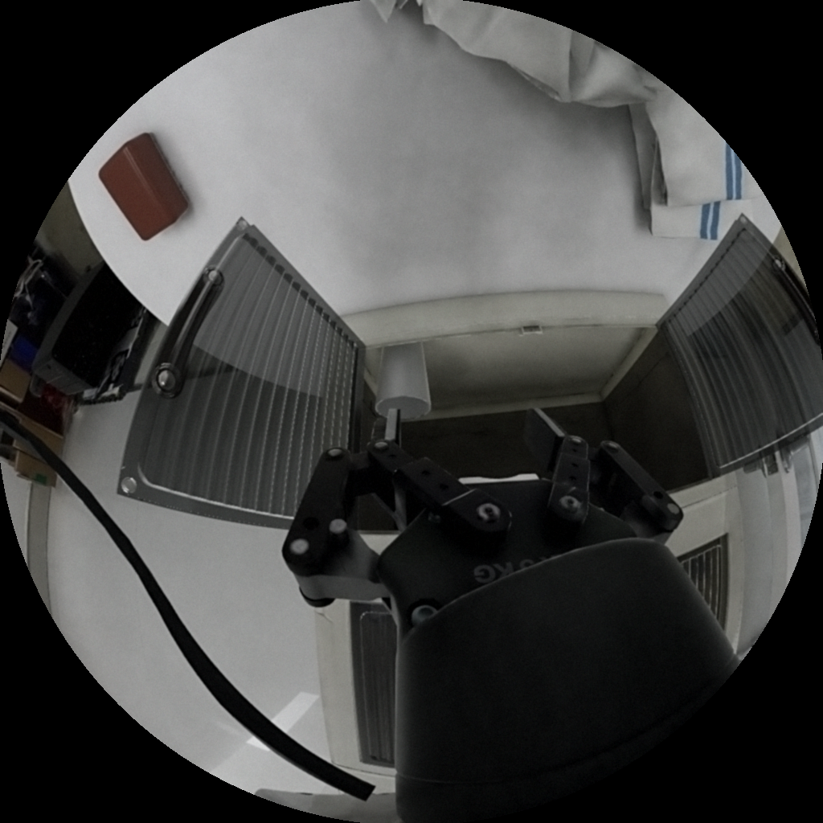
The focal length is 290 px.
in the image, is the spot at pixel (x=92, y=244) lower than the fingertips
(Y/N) N.
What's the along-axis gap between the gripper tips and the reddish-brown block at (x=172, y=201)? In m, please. Approx. 0.05 m.
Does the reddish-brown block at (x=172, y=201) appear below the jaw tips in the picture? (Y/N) N.
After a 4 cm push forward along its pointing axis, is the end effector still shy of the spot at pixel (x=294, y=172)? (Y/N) Y.
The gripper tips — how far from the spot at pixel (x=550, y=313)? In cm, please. Approx. 20 cm.
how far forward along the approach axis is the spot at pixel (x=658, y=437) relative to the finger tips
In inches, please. Approx. 4 in.
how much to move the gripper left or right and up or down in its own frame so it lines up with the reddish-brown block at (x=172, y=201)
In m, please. Left 0.23 m, then up 0.18 m.
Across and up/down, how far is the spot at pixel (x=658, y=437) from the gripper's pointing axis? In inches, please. Right 14 in, then down 4 in.
